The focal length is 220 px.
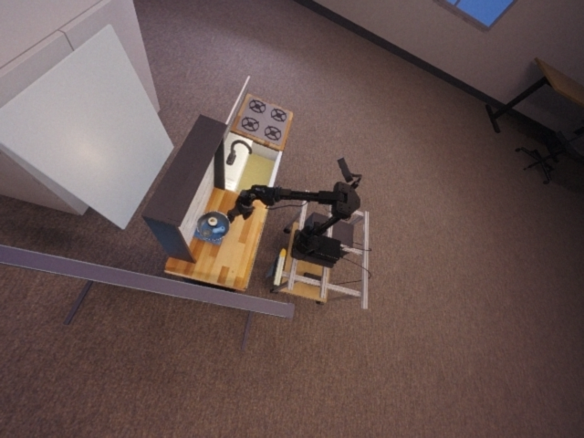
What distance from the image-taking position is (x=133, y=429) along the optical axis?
93.4cm

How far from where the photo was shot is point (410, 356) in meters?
1.46

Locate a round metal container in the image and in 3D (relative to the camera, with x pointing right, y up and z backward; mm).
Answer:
[213,214], at (-305, 16, -853)

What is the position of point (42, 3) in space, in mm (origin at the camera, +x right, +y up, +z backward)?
(-923, 798, -806)

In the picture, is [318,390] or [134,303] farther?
[318,390]

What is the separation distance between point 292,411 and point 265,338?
0.37 metres

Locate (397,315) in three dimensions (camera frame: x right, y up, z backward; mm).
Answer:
(749, -684, -1550)

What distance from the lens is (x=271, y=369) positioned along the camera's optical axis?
118.0 cm

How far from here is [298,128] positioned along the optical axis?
6.621 feet

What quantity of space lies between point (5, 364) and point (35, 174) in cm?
79.3

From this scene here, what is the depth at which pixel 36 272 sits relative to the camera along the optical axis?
1041mm

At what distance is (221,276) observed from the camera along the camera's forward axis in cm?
80.1

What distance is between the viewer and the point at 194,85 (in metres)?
1.83

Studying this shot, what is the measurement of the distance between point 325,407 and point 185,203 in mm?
1331

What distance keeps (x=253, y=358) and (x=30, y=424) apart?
2.879 feet

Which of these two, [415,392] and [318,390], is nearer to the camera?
[318,390]

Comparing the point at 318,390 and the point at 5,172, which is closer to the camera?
the point at 5,172

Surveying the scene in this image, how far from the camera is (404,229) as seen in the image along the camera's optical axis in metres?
1.92
